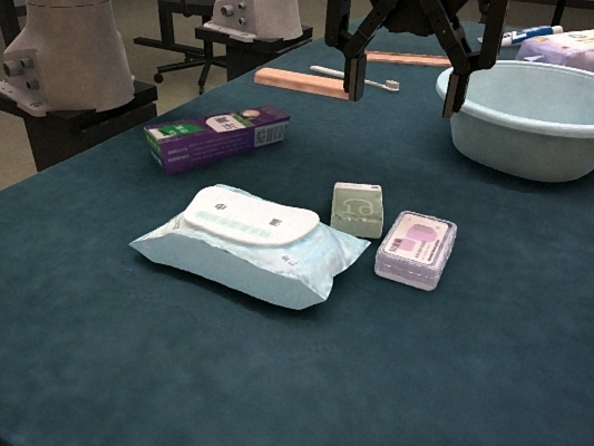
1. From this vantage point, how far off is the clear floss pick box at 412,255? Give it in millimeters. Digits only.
470
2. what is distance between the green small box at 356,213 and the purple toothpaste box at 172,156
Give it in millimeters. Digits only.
241
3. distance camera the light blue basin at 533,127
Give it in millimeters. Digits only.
580
